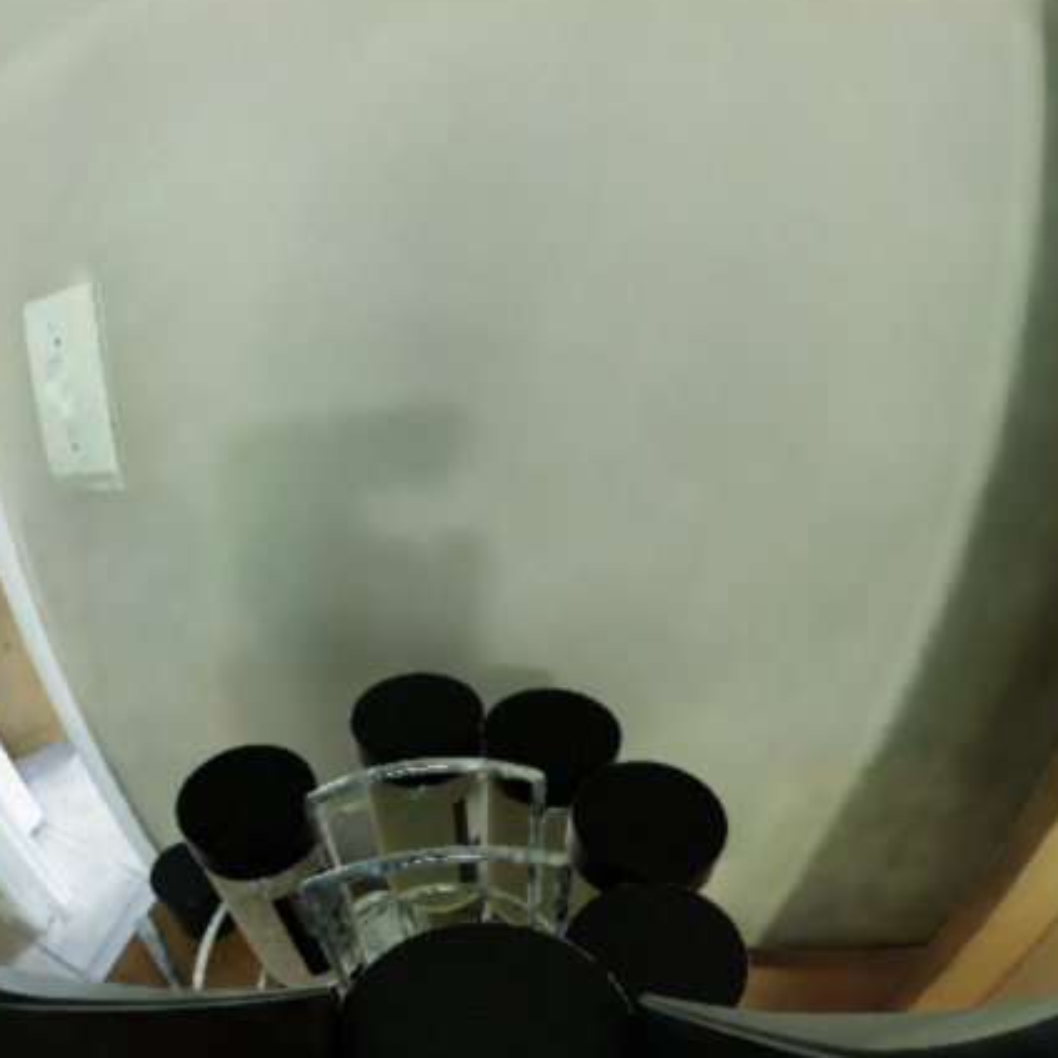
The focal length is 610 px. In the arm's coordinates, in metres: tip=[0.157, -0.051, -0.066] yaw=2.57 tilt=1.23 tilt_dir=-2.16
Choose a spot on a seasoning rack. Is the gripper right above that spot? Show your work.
Seasoning rack: pixel (318, 924)
Spot straight below the gripper: (477, 1032)
Offset right in the picture ≈ -0.039 m
Offset up in the picture ≈ 0.032 m
Picture right, in the arm's axes = (cos(yaw), sin(yaw)) = (cos(2.57), sin(2.57)) = (-0.841, 0.541)
Picture up, in the arm's axes = (-sin(yaw), cos(yaw)) = (-0.541, -0.841)
Move = offset right × picture right + offset up × picture up = -0.039 × (-0.841, 0.541) + 0.032 × (-0.541, -0.841) = (0.015, -0.048) m
Goal = tip + move = (0.157, -0.051) + (0.015, -0.048) = (0.172, -0.099) m
Distance to move = √(0.015² + (-0.048)²) = 0.050 m
Lined up (within 0.02 m)? 0.050 ≥ 0.02, so no
